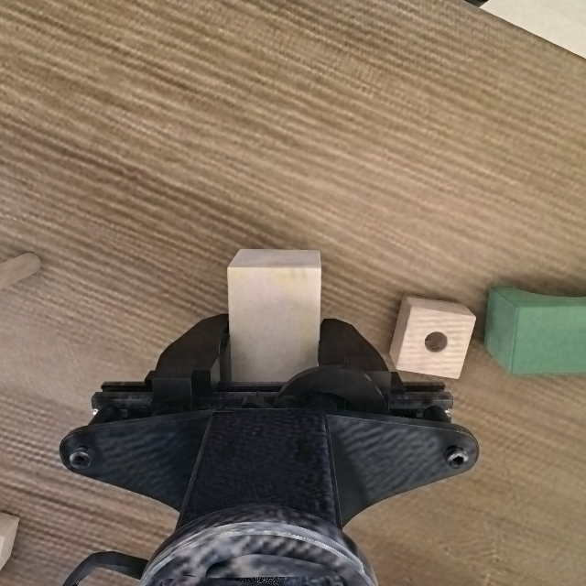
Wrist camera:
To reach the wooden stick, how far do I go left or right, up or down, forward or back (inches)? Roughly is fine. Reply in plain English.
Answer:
About 4 in to the left, 1 in up and 2 in forward.
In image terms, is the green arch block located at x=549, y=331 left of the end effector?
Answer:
No
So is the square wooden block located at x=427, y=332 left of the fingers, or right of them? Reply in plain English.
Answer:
For the square wooden block located at x=427, y=332, it's right.
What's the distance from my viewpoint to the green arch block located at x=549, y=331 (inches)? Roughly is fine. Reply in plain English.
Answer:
Looks like 7 in.
